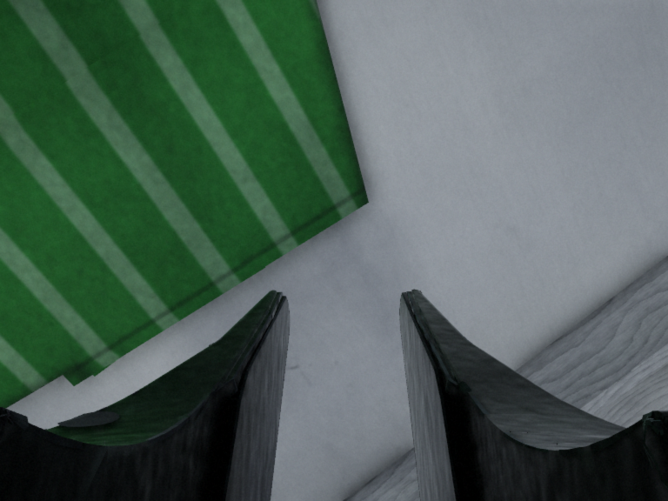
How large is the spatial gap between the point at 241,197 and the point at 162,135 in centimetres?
3.4

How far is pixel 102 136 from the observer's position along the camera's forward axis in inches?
8.10

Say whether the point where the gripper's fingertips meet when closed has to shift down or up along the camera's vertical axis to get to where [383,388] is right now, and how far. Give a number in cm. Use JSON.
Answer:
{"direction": "down", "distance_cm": 5.3}

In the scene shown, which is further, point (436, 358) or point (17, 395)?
point (17, 395)

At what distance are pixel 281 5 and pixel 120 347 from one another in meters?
0.132

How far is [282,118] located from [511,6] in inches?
3.66

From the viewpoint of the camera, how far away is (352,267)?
25.7cm

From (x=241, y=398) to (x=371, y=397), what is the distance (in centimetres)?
19.4

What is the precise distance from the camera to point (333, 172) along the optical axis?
0.230 meters

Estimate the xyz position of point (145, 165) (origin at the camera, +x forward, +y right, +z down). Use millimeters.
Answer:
(213, -62, -28)

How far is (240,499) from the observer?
0.327 ft

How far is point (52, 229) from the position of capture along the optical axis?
21.3 centimetres

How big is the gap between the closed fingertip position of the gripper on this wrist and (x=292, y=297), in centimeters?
11.2

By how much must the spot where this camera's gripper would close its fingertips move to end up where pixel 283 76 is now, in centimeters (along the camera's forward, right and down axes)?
(6.8, -1.8, -6.4)

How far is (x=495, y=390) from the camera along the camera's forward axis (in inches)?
3.47

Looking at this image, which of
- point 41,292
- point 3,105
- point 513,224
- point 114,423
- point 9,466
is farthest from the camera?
point 513,224

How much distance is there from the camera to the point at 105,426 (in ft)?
0.245

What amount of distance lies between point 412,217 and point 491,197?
3.4 cm

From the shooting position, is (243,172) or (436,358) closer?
(436,358)

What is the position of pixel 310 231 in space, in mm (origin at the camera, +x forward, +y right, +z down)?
(238, -9, -7)

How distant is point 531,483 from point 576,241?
0.775ft

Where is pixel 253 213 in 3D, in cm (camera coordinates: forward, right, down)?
(22.8, -2.8, -1.3)

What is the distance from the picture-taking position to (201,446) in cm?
8.5

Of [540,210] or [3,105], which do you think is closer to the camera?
[3,105]

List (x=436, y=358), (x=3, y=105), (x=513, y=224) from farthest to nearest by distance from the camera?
(x=513, y=224), (x=3, y=105), (x=436, y=358)

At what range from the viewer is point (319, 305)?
0.853ft

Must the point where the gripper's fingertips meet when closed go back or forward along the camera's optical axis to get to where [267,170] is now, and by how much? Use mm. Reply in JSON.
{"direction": "forward", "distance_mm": 78}
